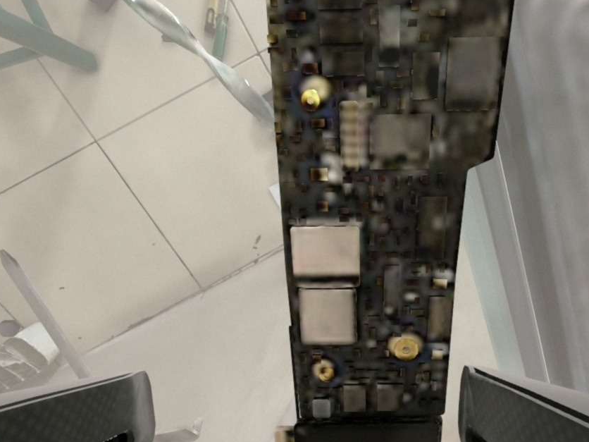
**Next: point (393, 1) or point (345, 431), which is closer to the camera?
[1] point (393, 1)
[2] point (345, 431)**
1

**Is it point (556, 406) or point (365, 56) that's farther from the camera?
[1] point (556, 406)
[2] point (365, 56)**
2

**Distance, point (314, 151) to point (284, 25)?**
2.3cm

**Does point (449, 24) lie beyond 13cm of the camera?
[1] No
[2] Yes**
1

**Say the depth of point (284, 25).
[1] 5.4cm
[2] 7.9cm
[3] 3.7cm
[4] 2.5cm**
2

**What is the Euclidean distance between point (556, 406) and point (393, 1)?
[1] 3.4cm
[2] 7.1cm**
2

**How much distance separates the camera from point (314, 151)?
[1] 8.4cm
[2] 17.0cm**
1

